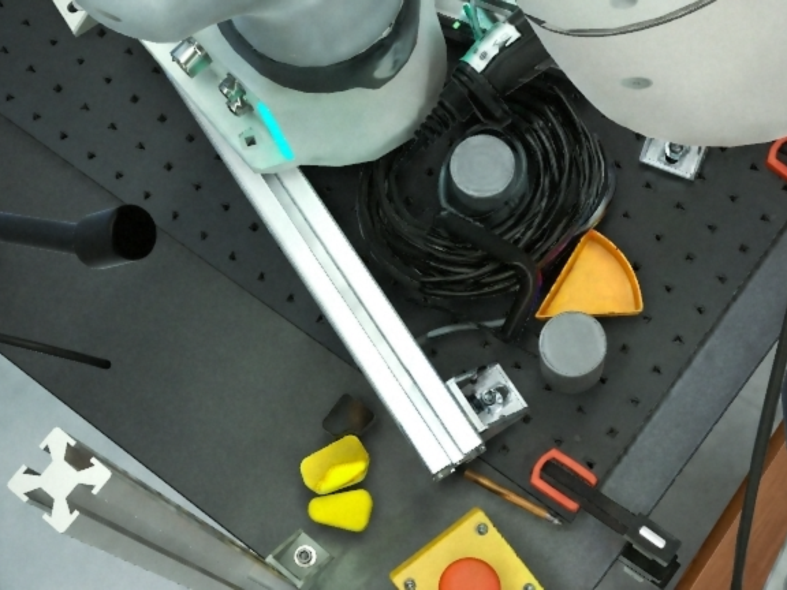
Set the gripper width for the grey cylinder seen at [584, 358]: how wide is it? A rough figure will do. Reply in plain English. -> 4 cm wide.
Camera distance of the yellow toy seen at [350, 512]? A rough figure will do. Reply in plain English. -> Somewhere near 117 cm.
